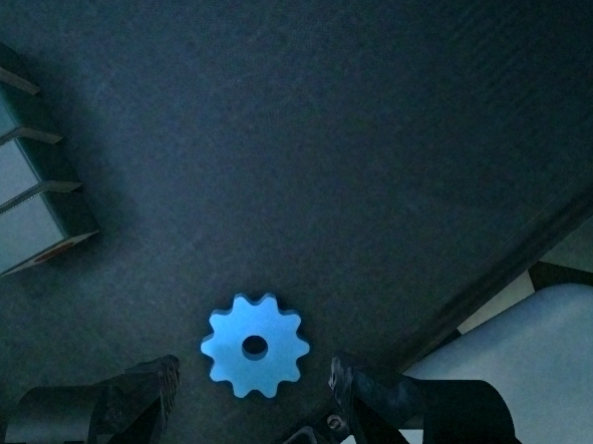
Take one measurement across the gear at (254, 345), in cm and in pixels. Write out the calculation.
True span ≈ 5.3 cm
Edges: (200, 345), (309, 345)
Span in pixels = 309 − 200 = 109 px
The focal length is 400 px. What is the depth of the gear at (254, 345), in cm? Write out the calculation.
Distance = focal length × true span ÷ span in pixels = 400 × 5.3 ÷ 109 = 19.4 cm
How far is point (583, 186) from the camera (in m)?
0.197
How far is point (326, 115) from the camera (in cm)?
19.4
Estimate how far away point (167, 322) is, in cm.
20.4
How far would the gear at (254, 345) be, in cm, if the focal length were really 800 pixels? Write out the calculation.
Distance = focal length × true span ÷ span in pixels = 800 × 5.3 ÷ 109 = 38.9 cm
